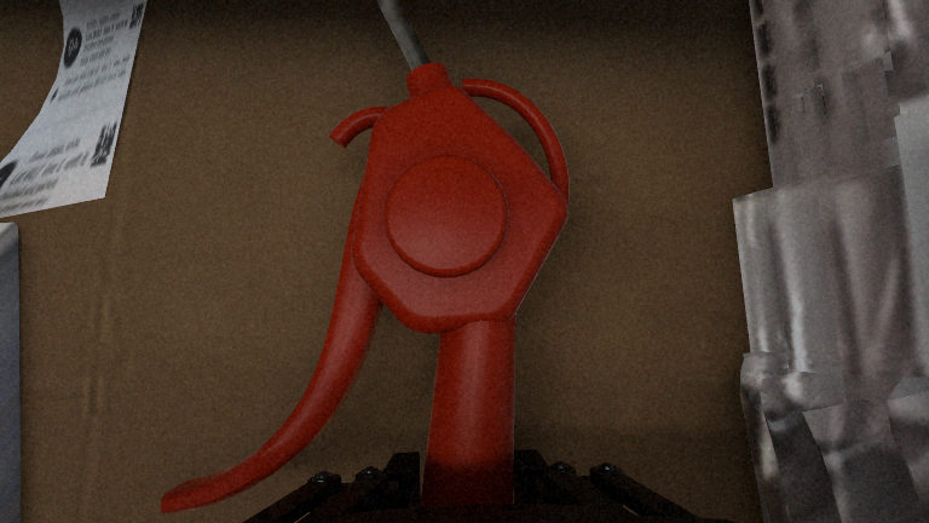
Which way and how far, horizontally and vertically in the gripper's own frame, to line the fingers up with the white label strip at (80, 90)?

Move 147 mm to the left and 130 mm up.

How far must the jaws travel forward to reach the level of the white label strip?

37 mm along the approach axis.

